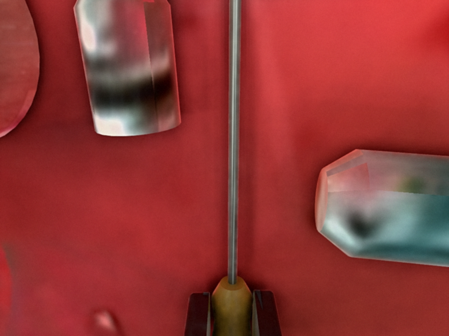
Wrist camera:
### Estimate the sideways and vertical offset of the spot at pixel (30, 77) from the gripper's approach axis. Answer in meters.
left: 0.059 m, then up: 0.080 m

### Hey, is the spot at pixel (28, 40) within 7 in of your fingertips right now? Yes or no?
yes

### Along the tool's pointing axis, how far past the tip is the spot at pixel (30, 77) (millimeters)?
6 mm

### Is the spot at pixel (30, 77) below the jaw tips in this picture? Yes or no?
no

